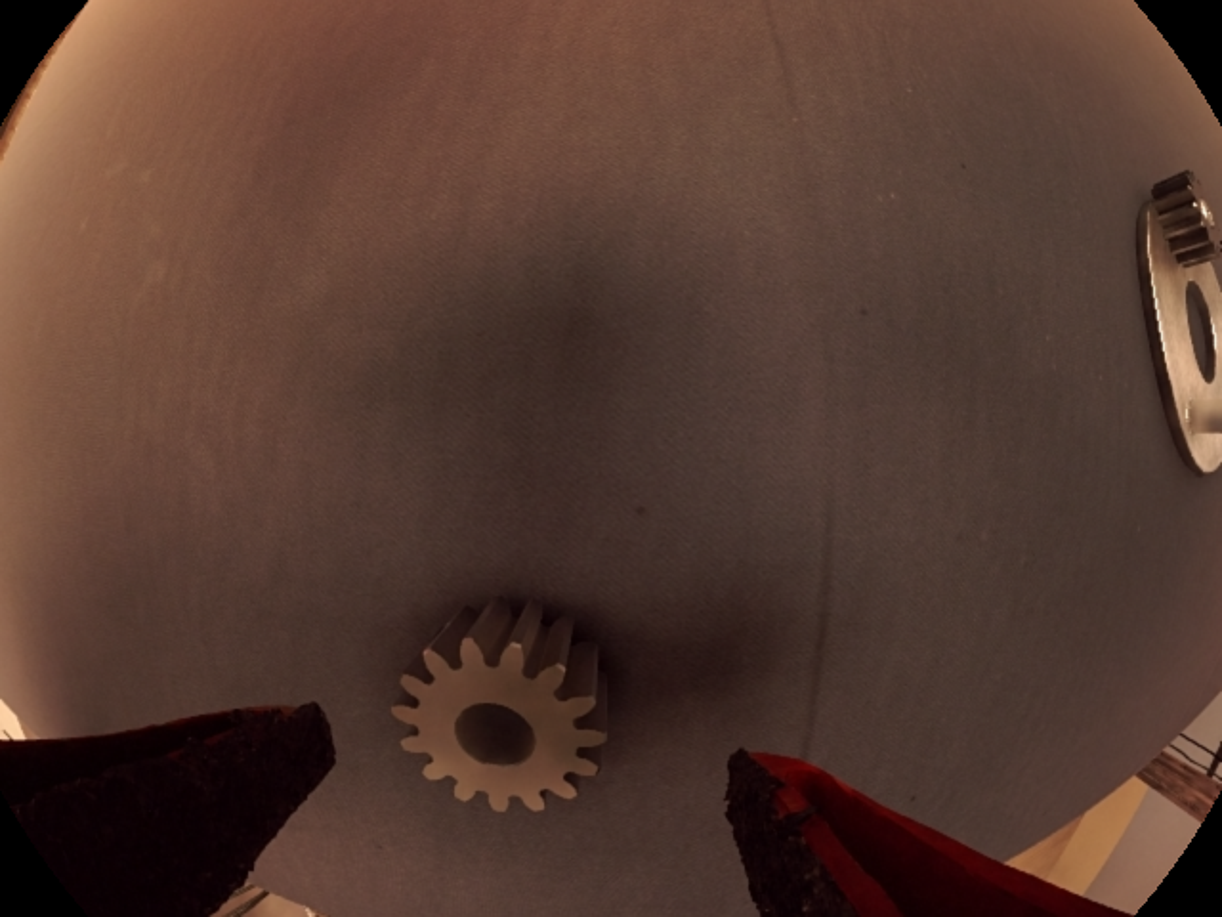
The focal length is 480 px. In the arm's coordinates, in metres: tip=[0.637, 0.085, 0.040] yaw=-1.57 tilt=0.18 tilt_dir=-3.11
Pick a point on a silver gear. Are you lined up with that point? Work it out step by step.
Silver gear: pixel (508, 715)
Going straight down, the gripper lands at: (543, 706)
Gap right in the image ≈ -0.011 m
Gap up in the image ≈ -0.016 m
Image right, in the arm's axes = (cos(yaw), sin(yaw)) = (cos(-1.57), sin(-1.57)) = (0.001, -1.000)
Image up, in the arm's axes = (-sin(yaw), cos(yaw)) = (1.000, 0.001)
Move = gap right × image right + gap up × image up = -0.011 × (0.001, -1.000) + (-0.016) × (1.000, 0.001) = (-0.016, 0.011) m
Target = tip + move = (0.637, 0.085) + (-0.016, 0.011) = (0.621, 0.096) m
Length of the move = √((-0.016)² + 0.011²) = 0.019 m
Lined up (within 0.02 m)? 0.019 < 0.02, so yes
